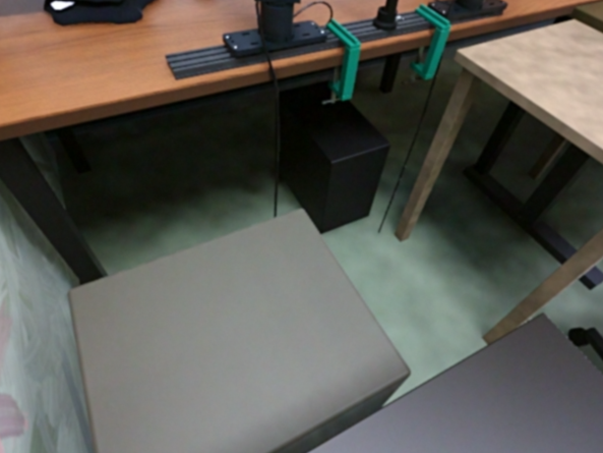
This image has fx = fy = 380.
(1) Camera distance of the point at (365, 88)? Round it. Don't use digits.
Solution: two hundred five centimetres
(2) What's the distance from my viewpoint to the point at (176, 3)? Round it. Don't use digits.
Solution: eighty-seven centimetres
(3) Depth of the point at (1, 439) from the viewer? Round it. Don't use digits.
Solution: fifty-three centimetres
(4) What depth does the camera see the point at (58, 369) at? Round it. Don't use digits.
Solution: eighty-two centimetres
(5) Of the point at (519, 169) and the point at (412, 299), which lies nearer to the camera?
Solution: the point at (412, 299)
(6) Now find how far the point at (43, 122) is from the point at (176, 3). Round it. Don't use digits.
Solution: forty-five centimetres
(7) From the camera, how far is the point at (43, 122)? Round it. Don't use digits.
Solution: sixty-one centimetres
